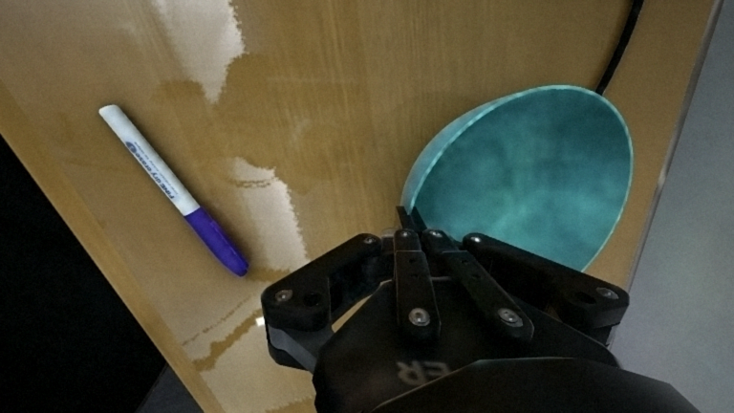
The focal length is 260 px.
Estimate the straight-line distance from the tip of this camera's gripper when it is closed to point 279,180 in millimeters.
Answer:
99

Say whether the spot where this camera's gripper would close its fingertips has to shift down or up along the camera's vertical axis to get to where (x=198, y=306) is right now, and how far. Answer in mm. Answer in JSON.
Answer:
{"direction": "down", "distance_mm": 77}

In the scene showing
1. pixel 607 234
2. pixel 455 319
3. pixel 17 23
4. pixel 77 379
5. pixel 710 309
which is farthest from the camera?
pixel 710 309

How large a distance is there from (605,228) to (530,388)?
23.2 cm

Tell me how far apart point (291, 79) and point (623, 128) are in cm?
21.6

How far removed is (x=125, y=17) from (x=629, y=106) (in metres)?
0.392

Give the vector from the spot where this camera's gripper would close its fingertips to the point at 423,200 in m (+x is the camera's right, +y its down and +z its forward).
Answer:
(0.024, -0.014, 0.050)

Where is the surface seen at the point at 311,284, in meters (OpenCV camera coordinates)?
(-0.020, 0.027, 0.091)

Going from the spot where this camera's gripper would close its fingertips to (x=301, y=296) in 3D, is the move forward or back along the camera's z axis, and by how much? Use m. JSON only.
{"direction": "back", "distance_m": 0.088}

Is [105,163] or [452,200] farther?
[452,200]

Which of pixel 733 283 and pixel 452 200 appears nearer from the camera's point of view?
pixel 452 200

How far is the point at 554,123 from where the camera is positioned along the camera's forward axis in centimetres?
19.4

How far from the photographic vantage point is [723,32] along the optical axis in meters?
0.246

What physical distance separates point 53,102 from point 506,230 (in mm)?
344

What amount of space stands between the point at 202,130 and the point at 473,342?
0.196 m

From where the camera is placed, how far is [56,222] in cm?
28.9

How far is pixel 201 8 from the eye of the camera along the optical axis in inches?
6.00

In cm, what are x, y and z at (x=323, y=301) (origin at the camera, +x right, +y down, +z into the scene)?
(-1.4, 3.1, 8.4)

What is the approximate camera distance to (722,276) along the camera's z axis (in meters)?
0.287

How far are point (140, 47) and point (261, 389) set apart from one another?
0.314 metres

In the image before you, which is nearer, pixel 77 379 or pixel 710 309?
pixel 77 379

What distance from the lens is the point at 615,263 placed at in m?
0.326

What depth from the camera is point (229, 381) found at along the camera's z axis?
0.264 m

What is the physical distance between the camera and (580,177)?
21.0 centimetres

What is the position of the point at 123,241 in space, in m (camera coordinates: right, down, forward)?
(-0.178, 0.026, 0.191)

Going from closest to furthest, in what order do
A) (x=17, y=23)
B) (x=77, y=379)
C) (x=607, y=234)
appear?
1. (x=17, y=23)
2. (x=607, y=234)
3. (x=77, y=379)

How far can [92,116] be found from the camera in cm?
16.0
